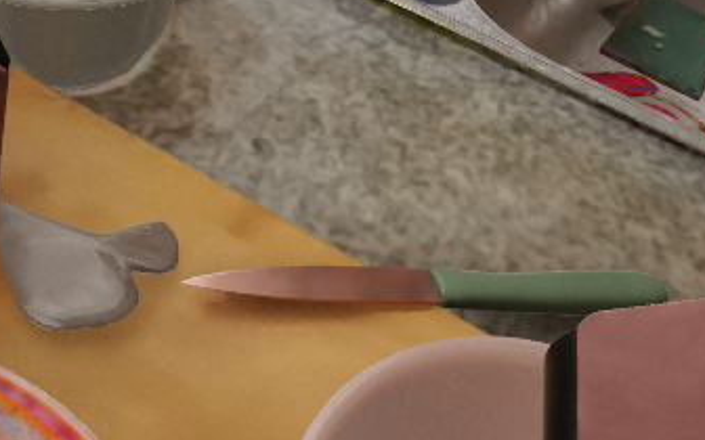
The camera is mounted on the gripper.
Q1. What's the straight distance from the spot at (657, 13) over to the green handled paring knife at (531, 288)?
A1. The distance separating the spot at (657, 13) and the green handled paring knife at (531, 288) is roughly 554 mm.

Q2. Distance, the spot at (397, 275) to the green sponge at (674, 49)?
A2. As the crow flies, the spot at (397, 275) to the green sponge at (674, 49) is 548 mm.

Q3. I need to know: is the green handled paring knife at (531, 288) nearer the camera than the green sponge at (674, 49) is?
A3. yes

